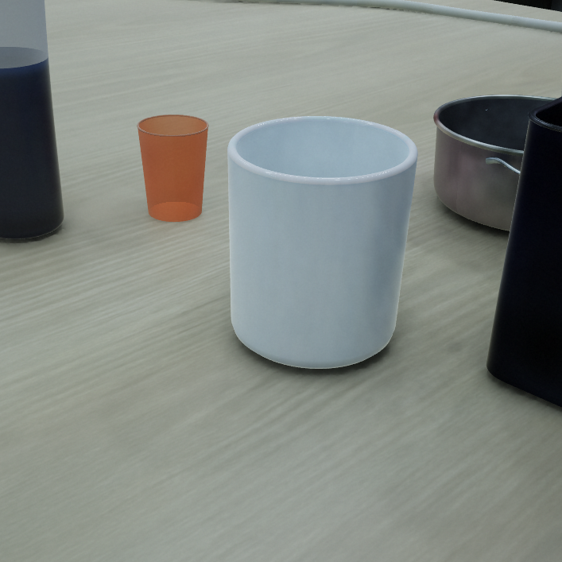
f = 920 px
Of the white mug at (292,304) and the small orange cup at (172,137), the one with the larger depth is the small orange cup.
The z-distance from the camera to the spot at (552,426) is 358 mm.
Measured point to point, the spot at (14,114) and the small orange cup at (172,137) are 84 mm apart.
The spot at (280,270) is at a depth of 365 mm.
